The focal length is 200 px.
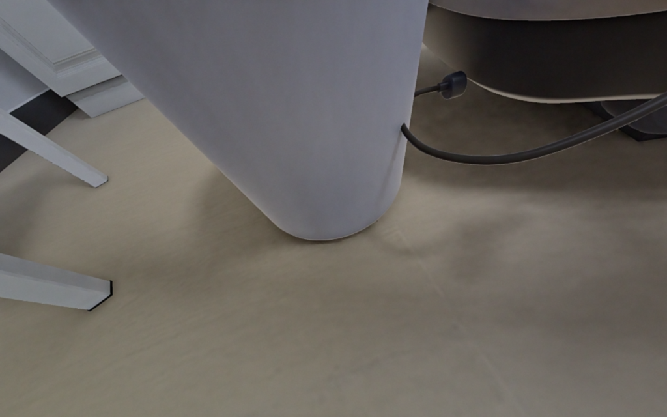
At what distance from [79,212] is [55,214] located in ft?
0.250

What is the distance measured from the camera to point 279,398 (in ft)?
0.503

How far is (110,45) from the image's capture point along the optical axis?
0.273ft

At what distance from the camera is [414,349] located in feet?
0.501

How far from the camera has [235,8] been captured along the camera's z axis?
0.066 meters

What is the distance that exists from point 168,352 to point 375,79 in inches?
11.34

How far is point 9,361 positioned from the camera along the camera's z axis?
8.87 inches

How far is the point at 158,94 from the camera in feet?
0.325

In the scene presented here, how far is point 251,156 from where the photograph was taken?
120 mm

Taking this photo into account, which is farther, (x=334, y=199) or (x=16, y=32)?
(x=16, y=32)

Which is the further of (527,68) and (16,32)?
(16,32)

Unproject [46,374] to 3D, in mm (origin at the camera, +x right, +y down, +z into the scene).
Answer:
(-297, 172, 206)

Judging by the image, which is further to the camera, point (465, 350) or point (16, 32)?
point (16, 32)

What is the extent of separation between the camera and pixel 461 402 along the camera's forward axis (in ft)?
0.431

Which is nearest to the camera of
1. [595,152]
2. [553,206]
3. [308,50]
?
[308,50]

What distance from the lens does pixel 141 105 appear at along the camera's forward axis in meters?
0.752

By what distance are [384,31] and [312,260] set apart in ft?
0.627

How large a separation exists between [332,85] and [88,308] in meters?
0.372

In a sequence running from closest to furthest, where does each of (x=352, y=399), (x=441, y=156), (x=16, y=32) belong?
(x=441, y=156), (x=352, y=399), (x=16, y=32)

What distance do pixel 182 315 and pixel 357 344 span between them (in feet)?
0.613

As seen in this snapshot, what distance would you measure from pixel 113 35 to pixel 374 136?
0.125 meters

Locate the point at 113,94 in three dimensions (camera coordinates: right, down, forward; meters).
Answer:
(-0.850, -0.440, 0.770)

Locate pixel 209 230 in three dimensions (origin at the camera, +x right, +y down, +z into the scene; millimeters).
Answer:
(-173, 31, 277)
